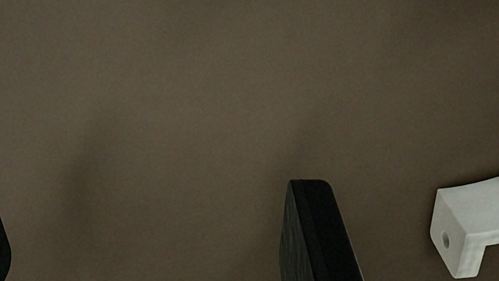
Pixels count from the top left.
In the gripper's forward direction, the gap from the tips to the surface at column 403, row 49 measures 45 millimetres.
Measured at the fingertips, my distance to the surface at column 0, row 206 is 81 millimetres.
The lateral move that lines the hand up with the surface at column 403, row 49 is 62 millimetres right.
